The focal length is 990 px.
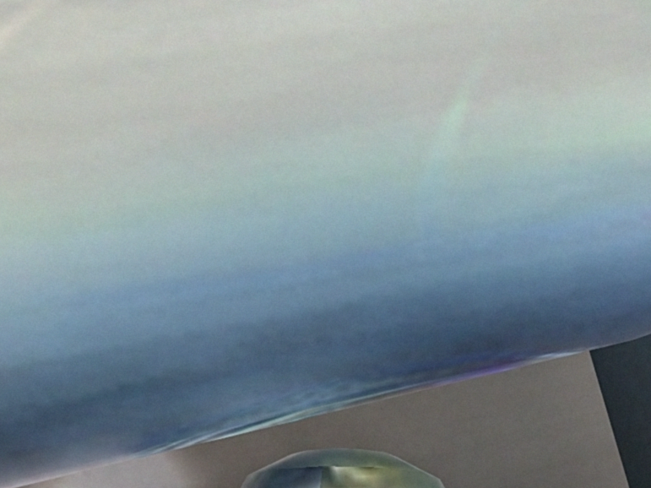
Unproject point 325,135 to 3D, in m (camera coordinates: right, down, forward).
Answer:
(0.000, -0.011, 0.100)

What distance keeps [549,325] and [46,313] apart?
57 millimetres

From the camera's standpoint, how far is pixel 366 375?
115 millimetres

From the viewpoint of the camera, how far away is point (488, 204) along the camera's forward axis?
0.104 meters

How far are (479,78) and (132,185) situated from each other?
0.037 m

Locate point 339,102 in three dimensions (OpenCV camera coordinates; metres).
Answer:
(0.001, -0.014, 0.100)

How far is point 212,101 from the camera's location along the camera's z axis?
0.322 ft

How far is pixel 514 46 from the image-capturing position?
4.07 inches

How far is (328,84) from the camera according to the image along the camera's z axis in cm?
10.0

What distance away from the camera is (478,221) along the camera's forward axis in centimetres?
10.5

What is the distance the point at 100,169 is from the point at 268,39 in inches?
0.84

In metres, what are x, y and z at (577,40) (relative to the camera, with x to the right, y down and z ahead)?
(0.027, -0.021, 0.104)

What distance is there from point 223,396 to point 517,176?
40mm

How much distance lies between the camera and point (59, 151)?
9.6 cm

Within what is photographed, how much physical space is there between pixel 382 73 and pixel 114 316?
0.036 meters

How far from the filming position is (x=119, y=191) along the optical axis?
0.097 m

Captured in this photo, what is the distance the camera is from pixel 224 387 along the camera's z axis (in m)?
0.109

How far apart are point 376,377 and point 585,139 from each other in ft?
0.119
